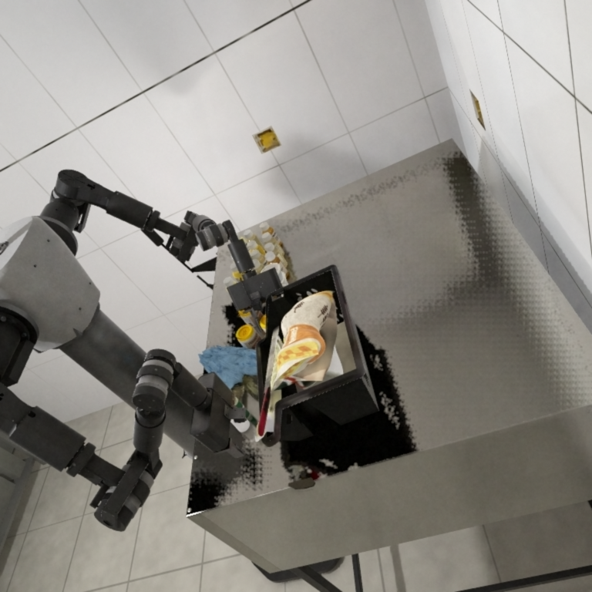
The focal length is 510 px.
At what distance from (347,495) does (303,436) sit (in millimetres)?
162

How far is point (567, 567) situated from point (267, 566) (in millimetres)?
1165

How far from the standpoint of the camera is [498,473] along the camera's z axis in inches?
44.15

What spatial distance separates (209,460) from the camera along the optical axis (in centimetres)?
128.3

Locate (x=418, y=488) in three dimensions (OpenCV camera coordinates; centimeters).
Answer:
(27.5, 43.3, 115.2)

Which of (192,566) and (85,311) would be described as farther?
(192,566)

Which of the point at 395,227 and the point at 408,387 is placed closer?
the point at 408,387

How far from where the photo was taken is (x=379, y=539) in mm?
1331

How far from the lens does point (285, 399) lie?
1.052 metres

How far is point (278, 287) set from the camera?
55.10 inches

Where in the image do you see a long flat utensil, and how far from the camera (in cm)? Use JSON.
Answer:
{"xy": [266, 404], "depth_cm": 113.2}

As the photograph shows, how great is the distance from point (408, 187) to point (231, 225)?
0.633 meters

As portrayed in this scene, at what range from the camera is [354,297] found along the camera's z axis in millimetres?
1442

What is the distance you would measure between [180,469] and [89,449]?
2052mm

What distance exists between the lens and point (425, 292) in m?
1.333

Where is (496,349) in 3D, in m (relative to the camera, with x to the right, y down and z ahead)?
(0.442, 0.118, 1.126)

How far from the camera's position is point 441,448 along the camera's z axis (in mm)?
1041

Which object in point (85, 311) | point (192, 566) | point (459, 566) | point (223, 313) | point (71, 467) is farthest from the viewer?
point (192, 566)
